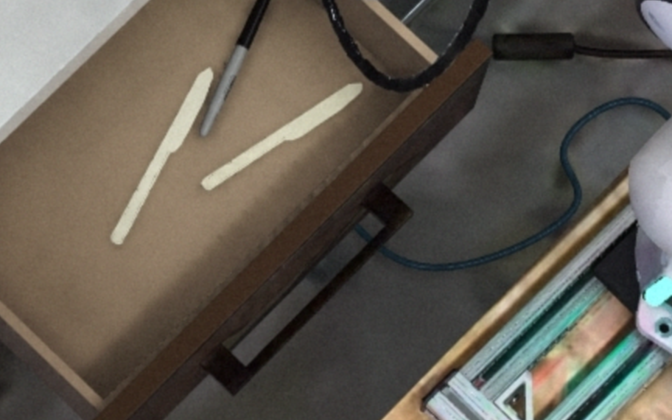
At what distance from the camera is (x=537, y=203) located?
3.34m

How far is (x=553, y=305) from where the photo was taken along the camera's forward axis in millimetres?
2502

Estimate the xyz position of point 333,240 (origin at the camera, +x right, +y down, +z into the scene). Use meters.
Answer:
(-0.002, 0.025, 2.588)

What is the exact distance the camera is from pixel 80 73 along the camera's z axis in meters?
2.62

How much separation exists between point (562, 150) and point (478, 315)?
8.05 inches

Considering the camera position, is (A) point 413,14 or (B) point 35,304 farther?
(A) point 413,14

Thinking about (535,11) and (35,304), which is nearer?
(35,304)

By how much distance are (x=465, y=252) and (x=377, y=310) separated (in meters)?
0.12

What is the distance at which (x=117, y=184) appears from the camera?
2.60 m

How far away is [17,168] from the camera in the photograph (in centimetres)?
260.0

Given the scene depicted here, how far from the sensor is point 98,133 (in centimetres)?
261.2

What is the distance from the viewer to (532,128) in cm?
335.9

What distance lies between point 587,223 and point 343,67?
0.26 meters

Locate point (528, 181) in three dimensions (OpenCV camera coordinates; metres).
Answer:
(0.208, -0.031, 3.343)

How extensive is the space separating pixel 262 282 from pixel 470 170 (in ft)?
3.01

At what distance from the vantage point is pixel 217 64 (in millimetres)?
2633

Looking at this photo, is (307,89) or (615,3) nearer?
(307,89)
